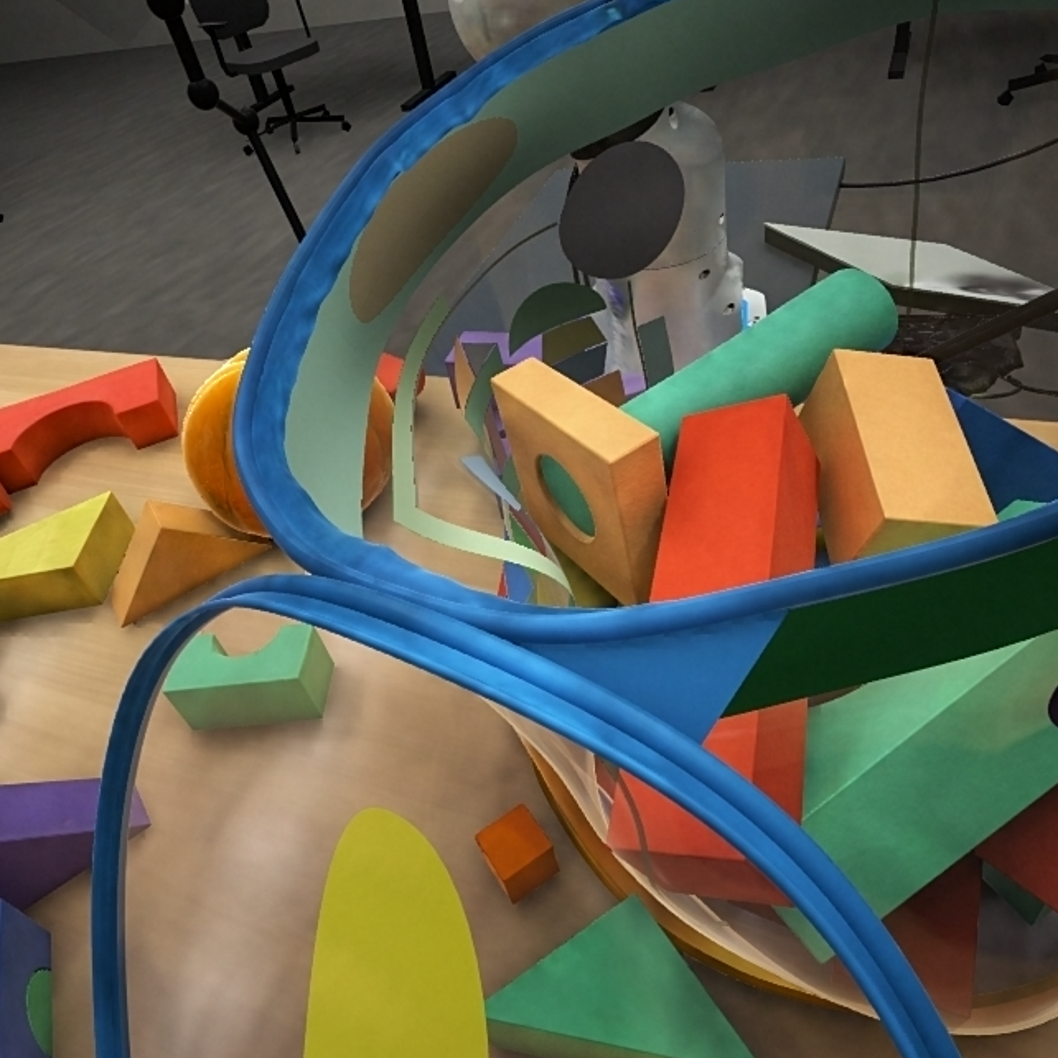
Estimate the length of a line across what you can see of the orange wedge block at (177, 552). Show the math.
Real size: about 6.4 cm
Endpoints: (148, 499), (197, 588)
Size in pixels = sqrt((197 - 148)^2 + (588 - 499)^2) = 102 px
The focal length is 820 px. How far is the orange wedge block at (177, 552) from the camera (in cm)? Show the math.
Depth = focal length * real size / size in pixels = 820 * 6.4 / 102 = 51.5 cm
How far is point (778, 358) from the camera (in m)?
0.30
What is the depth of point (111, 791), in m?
0.27
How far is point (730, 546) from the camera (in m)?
0.24
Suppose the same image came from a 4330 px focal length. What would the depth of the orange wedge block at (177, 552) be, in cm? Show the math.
Depth = focal length * real size / size in pixels = 4330 * 6.4 / 102 = 271.7 cm
